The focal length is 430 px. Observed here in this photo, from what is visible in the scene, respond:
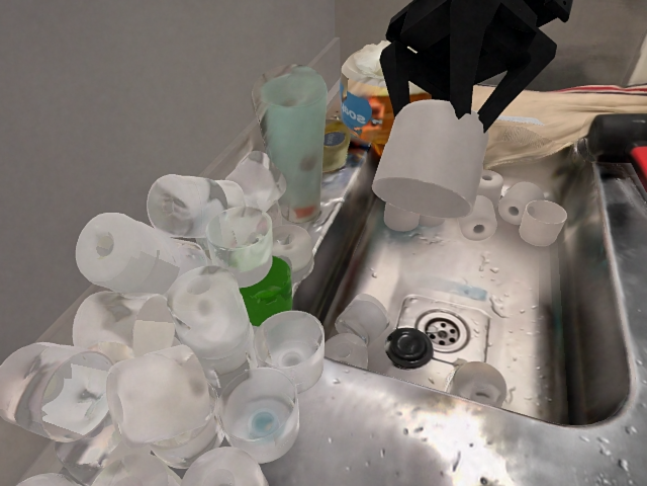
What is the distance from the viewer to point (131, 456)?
309mm

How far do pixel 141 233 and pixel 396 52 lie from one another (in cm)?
22.8

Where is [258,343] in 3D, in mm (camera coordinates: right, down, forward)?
(-59, 91, 391)

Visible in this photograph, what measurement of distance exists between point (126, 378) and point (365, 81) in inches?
20.56

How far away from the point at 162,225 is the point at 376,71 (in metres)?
0.444

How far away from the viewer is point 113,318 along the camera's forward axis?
323 millimetres

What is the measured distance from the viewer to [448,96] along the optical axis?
0.303 m

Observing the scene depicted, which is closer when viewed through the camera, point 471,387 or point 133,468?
point 133,468

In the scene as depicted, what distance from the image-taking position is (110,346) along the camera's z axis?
322mm

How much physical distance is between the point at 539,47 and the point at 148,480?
0.368m

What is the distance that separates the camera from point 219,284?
0.353 metres

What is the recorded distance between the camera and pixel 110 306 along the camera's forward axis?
32.9 centimetres

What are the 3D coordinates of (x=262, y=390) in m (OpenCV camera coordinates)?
(-0.054, 0.129, 0.379)

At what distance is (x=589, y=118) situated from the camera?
0.657m

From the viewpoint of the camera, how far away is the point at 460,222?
27.83 inches

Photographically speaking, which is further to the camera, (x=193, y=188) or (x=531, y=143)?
(x=531, y=143)

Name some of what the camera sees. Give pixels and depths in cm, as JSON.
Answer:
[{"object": "white short cylinder", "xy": [431, 172], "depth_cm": 22.9}]

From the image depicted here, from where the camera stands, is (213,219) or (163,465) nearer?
(163,465)
